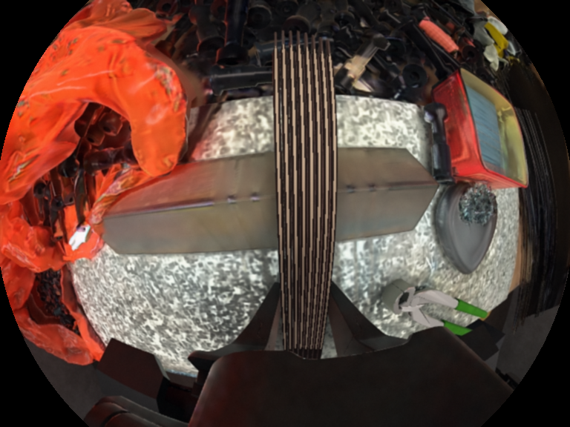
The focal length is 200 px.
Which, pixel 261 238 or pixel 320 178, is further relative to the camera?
pixel 261 238

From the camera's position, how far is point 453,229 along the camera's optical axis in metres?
0.130

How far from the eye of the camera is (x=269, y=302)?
108 mm

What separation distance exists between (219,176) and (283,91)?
6.6cm

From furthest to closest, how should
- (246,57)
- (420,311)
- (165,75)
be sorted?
(420,311), (246,57), (165,75)

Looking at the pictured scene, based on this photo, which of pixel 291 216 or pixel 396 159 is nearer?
pixel 291 216

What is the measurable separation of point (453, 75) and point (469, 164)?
86 millimetres

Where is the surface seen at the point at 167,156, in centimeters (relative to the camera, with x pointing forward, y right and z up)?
(10.0, -6.9, 3.3)

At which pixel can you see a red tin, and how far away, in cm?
(467, 149), 10.8 cm

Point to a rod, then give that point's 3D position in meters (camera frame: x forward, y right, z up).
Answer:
(315, 82), at (0.083, 0.015, 0.064)

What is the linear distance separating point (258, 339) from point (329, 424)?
80 millimetres

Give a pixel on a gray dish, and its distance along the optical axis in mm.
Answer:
[467,256], 133 mm

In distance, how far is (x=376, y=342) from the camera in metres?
0.069

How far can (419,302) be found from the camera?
0.133 metres

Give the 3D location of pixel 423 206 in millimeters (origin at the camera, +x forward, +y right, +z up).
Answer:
(121, 100, 5)

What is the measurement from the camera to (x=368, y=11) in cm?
13.6

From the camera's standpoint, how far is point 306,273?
115 mm

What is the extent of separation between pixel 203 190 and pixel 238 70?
0.093 metres

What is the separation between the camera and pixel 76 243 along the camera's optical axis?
13.3 centimetres

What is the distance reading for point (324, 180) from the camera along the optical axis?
0.096m
